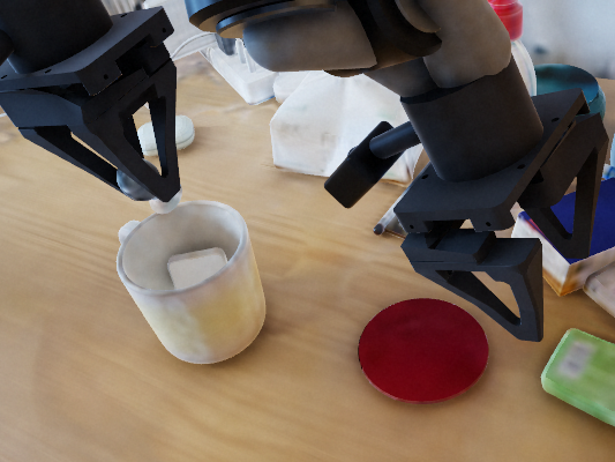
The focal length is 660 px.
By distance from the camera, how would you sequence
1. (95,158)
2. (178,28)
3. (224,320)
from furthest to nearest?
1. (178,28)
2. (224,320)
3. (95,158)

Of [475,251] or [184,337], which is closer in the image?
[475,251]

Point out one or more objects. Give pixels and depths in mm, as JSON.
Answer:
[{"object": "mug", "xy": [143, 255], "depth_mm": 460}, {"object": "red round coaster", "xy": [411, 367], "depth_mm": 426}]

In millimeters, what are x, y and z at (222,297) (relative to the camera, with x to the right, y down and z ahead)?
(-53, 42, 416)

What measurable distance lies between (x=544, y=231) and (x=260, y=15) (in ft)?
0.795

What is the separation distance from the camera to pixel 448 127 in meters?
0.305

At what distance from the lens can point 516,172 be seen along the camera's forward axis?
0.302 meters

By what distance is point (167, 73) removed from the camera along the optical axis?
0.364 meters

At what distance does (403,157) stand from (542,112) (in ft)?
0.674

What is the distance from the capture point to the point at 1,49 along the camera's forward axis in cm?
31.9

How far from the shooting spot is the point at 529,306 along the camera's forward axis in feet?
1.076

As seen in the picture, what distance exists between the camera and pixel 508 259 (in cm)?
30.2

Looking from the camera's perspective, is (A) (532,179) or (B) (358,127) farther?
(B) (358,127)

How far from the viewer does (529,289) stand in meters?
0.310

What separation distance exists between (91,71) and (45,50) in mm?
35

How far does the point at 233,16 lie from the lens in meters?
0.232

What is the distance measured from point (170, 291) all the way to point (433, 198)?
0.172m

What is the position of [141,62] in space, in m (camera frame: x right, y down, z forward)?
(-0.088, -0.089, 0.353)
